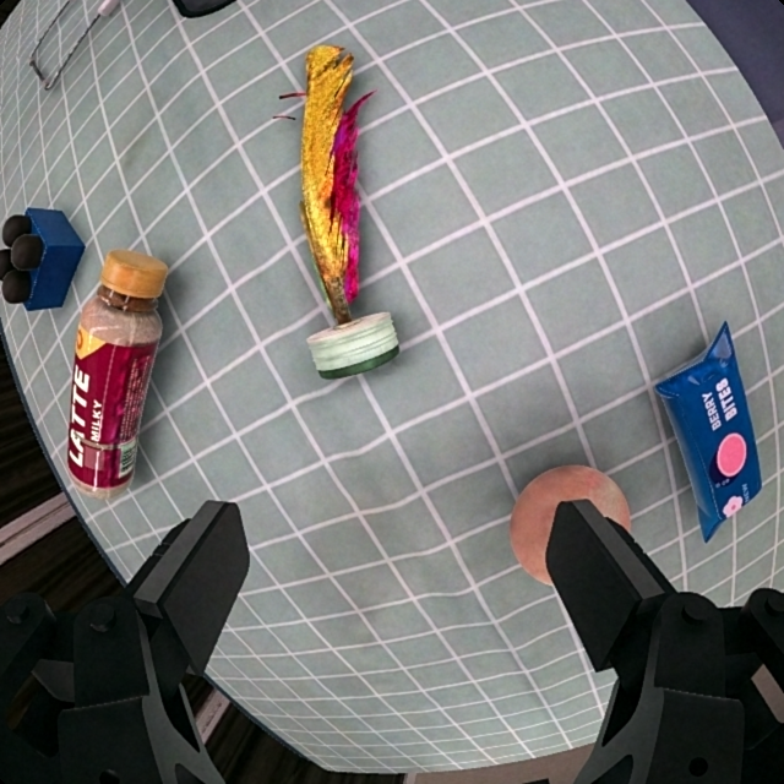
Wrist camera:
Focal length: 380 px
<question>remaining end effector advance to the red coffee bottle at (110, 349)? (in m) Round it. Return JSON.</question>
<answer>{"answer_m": 0.09}</answer>
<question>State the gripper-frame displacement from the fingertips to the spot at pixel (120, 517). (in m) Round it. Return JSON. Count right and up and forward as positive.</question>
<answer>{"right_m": -0.25, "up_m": -0.13, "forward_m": 0.15}</answer>
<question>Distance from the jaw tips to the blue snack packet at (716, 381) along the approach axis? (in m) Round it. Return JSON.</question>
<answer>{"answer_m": 0.06}</answer>
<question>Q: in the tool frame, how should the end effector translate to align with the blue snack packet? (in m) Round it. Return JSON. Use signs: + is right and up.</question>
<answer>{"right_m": 0.16, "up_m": 0.02}</answer>
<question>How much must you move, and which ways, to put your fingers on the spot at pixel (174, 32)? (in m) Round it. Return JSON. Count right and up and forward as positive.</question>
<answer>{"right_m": -0.16, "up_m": 0.27, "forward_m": 0.15}</answer>
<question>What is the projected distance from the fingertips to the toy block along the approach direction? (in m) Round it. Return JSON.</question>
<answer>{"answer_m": 0.13}</answer>
